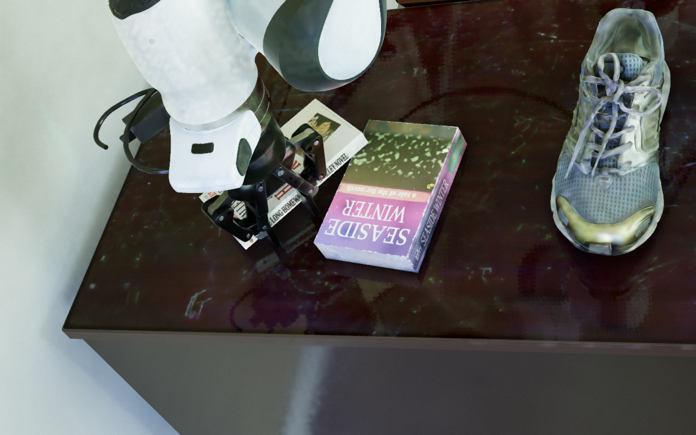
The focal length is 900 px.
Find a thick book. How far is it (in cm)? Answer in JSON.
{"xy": [407, 189], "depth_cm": 93.3}
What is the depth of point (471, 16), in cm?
111.1
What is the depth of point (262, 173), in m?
0.849
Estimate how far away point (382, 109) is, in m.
1.057
